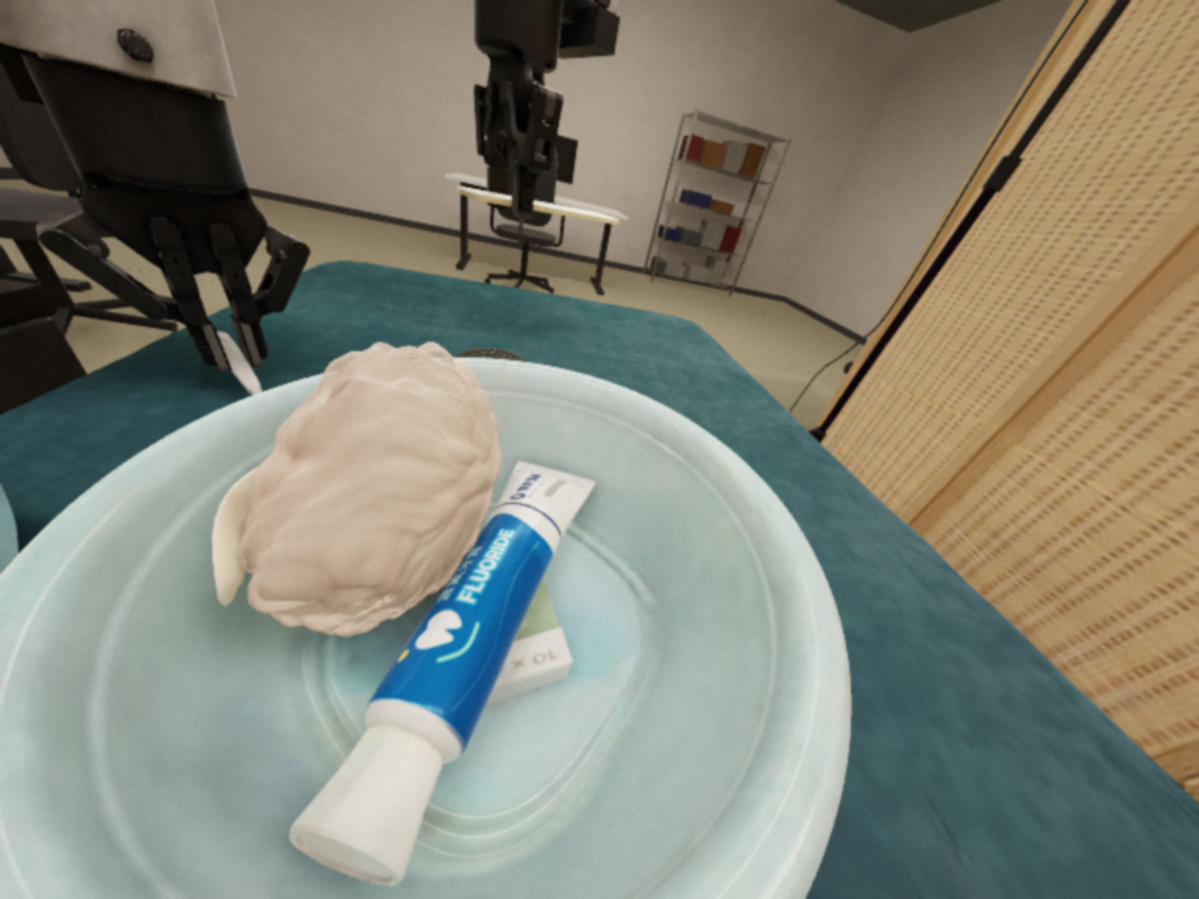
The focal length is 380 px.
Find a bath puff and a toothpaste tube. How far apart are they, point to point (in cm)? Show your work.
Bath puff: pixel (353, 476), depth: about 11.5 cm
Toothpaste tube: pixel (537, 504), depth: about 20.2 cm
Gap across the image: about 4.7 cm
Depth gap = 20.2 - 11.5 = 8.7 cm
Total distance = sqrt(gap across the image^2 + depth gap^2) = sqrt(4.7^2 + 8.7^2) = 9.9 cm
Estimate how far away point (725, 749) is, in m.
0.12
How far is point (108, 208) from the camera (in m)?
0.22
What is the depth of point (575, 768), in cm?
15.8
